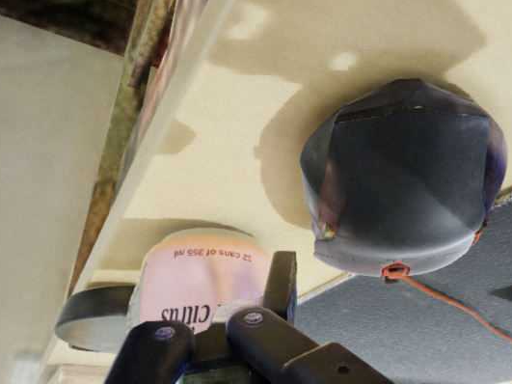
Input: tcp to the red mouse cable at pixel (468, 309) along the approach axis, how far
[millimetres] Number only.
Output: 140
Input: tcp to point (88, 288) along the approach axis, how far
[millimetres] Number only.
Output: 120
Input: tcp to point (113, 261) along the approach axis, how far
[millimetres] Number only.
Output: 90
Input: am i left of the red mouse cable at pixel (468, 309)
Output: yep
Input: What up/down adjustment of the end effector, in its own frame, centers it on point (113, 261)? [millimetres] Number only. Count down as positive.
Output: 45
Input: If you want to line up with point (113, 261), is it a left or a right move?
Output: left
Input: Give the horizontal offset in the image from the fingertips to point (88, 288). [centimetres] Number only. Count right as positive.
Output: -18.3
